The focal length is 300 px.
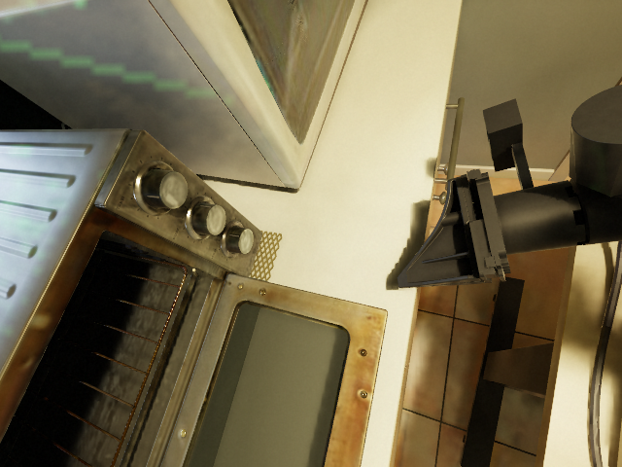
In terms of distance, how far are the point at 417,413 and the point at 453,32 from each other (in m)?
1.141

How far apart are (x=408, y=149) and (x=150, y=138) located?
1.105 ft

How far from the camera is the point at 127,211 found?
0.733ft

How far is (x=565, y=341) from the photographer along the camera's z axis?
436 mm

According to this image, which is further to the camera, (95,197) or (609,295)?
(609,295)

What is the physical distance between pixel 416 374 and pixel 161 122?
116.5cm

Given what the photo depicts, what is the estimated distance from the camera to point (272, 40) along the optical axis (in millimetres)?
302

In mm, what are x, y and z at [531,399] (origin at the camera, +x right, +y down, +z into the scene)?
(711, 539, 1031)

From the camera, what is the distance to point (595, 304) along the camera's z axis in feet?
1.448

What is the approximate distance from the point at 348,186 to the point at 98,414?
43.5 cm

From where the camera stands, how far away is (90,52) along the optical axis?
284 mm

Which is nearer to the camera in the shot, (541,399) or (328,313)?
(328,313)

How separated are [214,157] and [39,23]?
0.692ft

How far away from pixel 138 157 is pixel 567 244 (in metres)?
0.352

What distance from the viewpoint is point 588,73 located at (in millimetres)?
839

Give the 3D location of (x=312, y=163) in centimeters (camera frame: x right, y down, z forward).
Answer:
(0.0, -10.9, 47.8)

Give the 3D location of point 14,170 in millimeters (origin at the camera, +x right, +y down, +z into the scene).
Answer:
(-263, -55, 254)

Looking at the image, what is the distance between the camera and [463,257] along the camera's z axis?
0.977ft

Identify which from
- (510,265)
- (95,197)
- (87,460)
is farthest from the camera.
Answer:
(510,265)

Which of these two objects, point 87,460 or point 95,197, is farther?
point 87,460

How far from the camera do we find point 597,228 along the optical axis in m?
0.246

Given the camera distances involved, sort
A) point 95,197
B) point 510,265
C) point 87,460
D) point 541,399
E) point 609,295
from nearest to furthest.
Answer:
1. point 95,197
2. point 87,460
3. point 609,295
4. point 541,399
5. point 510,265

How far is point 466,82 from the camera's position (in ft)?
3.113
